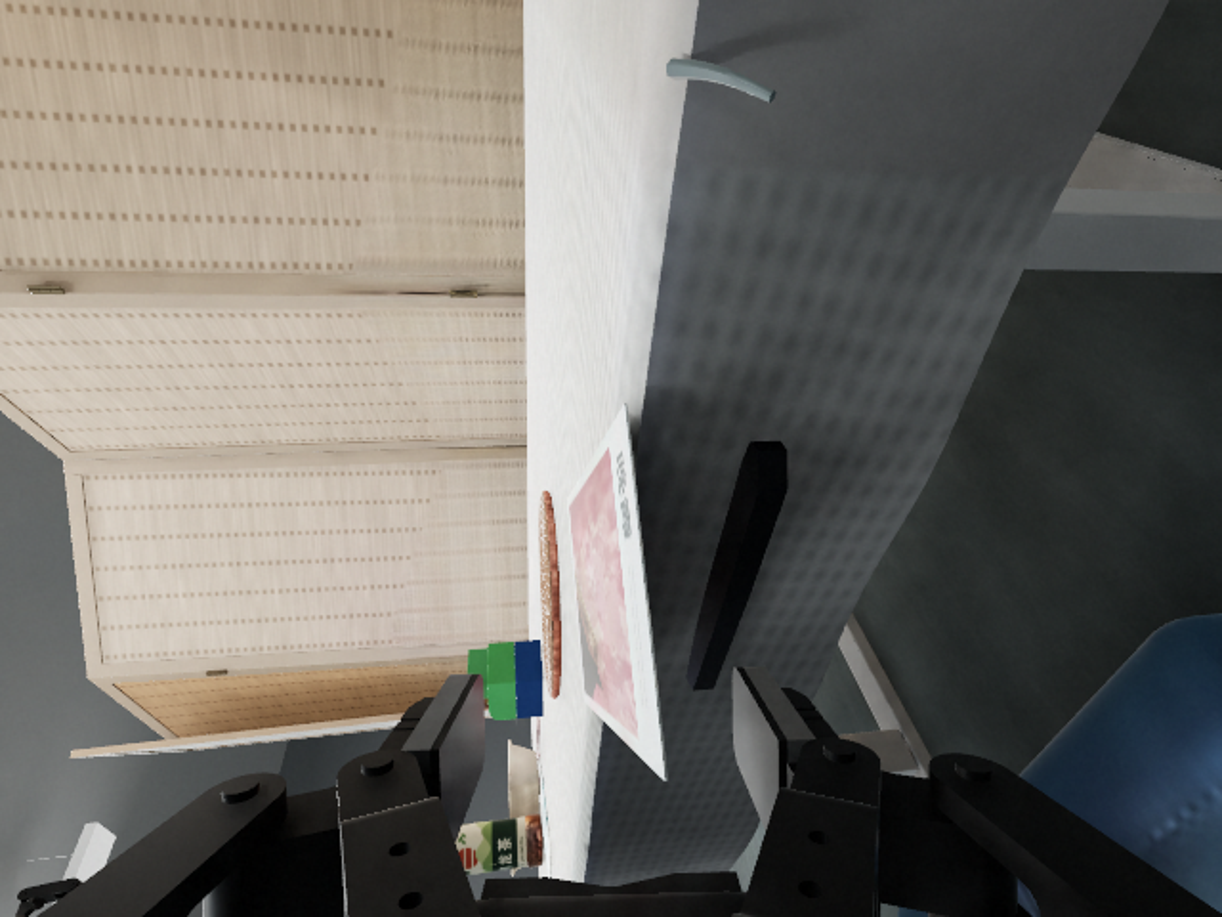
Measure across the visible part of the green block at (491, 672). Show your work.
Real size ~ 8.1 cm
Edges: (491, 644), (491, 716)
Apparent size = 716 - 644 = 72 px
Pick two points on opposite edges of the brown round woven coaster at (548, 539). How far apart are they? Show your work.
Real size ~ 14.8 cm
Edges: (546, 491), (554, 698)
Apparent size = sqrt((554 - 546)**2 + (698 - 491)**2) = 207 px
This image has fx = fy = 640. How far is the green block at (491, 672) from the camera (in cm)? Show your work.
Distance = focal length * real size / apparent size = 640 * 8.1 / 72 = 72.0 cm
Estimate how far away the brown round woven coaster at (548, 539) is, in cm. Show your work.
Distance = focal length * real size / apparent size = 640 * 14.8 / 207 = 45.8 cm
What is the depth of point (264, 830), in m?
0.092
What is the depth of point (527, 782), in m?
0.995
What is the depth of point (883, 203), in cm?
15.1
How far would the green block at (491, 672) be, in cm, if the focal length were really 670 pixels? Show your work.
Distance = focal length * real size / apparent size = 670 * 8.1 / 72 = 75.4 cm
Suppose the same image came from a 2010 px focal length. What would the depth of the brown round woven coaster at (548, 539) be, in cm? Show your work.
Distance = focal length * real size / apparent size = 2010 * 14.8 / 207 = 143.7 cm
